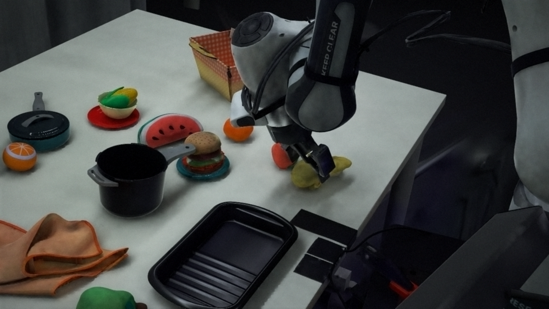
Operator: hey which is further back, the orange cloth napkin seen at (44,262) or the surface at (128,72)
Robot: the surface at (128,72)
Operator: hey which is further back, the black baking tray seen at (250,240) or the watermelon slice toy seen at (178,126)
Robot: the watermelon slice toy
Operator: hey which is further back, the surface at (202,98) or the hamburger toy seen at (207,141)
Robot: the surface at (202,98)
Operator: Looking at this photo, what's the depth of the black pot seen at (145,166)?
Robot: about 1.18 m
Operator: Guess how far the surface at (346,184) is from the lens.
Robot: about 1.26 m
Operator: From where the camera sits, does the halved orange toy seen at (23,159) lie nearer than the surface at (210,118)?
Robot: yes
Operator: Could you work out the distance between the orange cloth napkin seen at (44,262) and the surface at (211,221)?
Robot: about 0.26 m
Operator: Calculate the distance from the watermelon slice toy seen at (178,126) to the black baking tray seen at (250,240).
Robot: about 0.34 m
